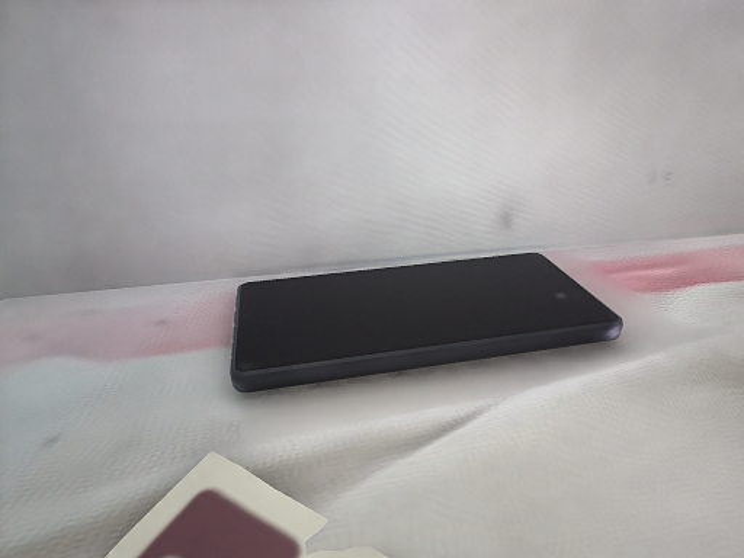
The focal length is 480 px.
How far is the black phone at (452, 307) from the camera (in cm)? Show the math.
Actual span: about 15.5 cm
Edges: (232, 339), (586, 289)
Span in pixels = sqrt((586 - 232)^2 + (339 - 289)^2) = 358 px
Distance from the camera = focal length * actual span / span in pixels = 480 * 15.5 / 358 = 20.8 cm
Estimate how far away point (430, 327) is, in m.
0.191
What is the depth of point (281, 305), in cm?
20.7
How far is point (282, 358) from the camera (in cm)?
17.5
